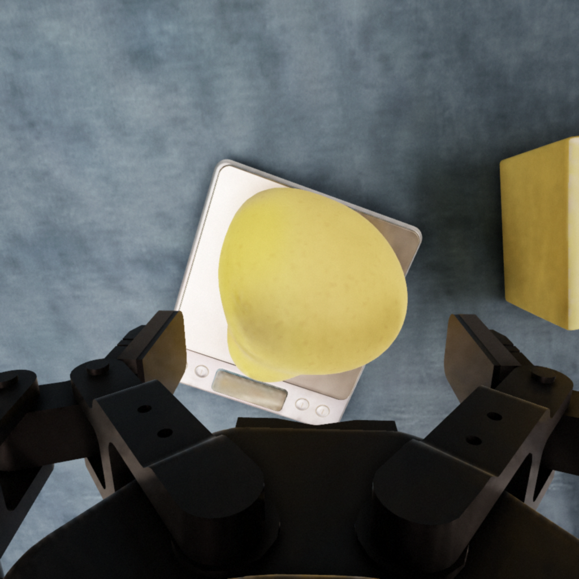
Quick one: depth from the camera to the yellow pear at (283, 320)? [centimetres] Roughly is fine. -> 15
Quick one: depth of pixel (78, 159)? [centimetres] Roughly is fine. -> 23
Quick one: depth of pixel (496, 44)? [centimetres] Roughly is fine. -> 21
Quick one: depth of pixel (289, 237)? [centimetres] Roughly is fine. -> 16
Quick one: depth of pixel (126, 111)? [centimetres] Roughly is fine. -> 22
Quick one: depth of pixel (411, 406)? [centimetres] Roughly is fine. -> 27
